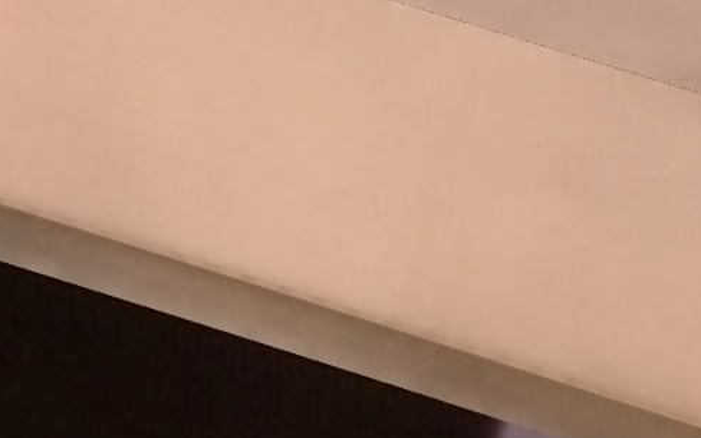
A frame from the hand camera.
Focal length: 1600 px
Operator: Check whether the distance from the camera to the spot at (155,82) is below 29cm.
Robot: Yes.
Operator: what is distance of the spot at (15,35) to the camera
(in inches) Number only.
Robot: 7.2
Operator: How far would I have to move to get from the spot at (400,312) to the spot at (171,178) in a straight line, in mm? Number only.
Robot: 30
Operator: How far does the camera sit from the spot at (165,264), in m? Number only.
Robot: 0.174
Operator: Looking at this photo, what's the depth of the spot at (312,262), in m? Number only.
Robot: 0.178
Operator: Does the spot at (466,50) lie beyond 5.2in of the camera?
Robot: Yes.
